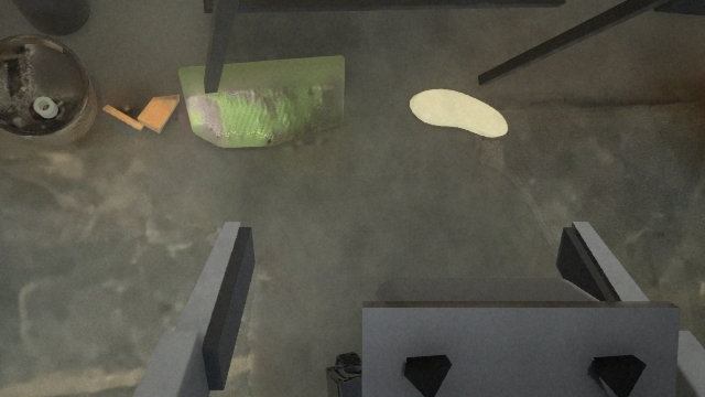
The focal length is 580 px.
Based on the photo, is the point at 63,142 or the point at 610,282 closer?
the point at 610,282

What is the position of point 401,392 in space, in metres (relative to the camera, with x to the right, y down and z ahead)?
(0.004, 0.017, 0.050)

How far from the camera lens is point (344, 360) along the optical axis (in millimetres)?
1427

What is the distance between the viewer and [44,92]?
1216 millimetres

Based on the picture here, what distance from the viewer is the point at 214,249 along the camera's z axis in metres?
0.141

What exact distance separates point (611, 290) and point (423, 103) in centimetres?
150.1

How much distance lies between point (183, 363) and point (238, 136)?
133.4cm

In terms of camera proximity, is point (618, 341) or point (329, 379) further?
point (329, 379)

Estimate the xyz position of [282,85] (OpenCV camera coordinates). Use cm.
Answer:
(-17.3, -27.9, 142.6)

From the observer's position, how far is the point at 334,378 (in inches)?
47.71

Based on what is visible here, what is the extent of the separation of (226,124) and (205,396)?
131.5cm

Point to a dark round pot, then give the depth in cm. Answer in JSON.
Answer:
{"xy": [50, 92], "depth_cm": 121.9}

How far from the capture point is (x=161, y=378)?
100 millimetres

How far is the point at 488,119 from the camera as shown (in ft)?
5.416

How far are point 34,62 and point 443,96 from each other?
100.7 cm

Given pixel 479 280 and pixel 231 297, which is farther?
pixel 231 297

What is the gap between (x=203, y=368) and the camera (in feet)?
0.375

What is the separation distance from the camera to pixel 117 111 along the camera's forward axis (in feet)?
4.418
